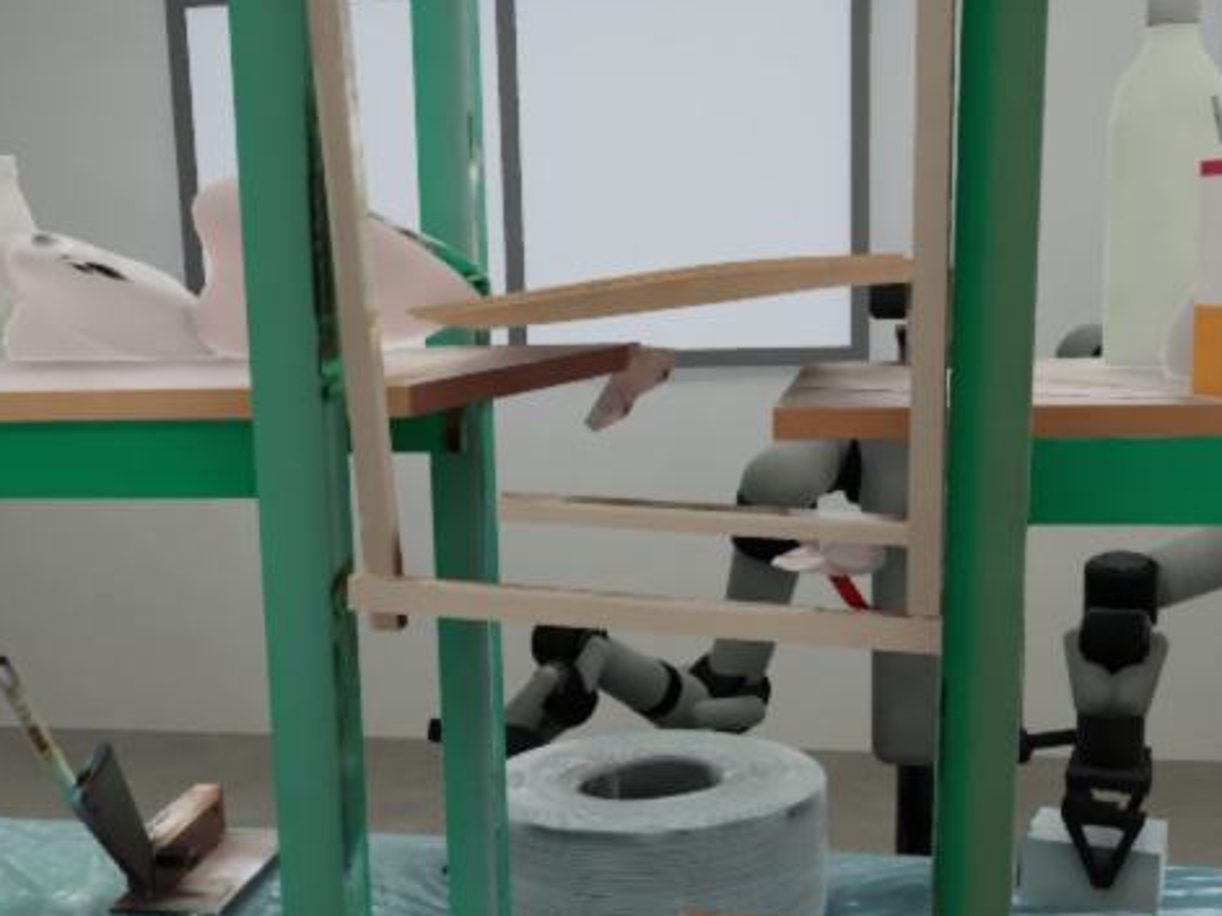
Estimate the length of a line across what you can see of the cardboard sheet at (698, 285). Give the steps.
Physical span ≈ 25.8 cm
Edges: (419, 319), (913, 260)
Apparent span = √((913 − 419)² + (319 − 260)²) = 498 px
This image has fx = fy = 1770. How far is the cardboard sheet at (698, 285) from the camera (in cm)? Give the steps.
Depth = focal length × physical span ÷ apparent span = 1770 × 25.8 ÷ 498 = 91.7 cm
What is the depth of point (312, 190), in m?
0.900
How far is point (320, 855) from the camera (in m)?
0.972
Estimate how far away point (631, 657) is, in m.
1.875
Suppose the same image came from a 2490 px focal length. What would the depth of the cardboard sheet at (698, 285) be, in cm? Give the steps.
Depth = focal length × physical span ÷ apparent span = 2490 × 25.8 ÷ 498 = 129.0 cm
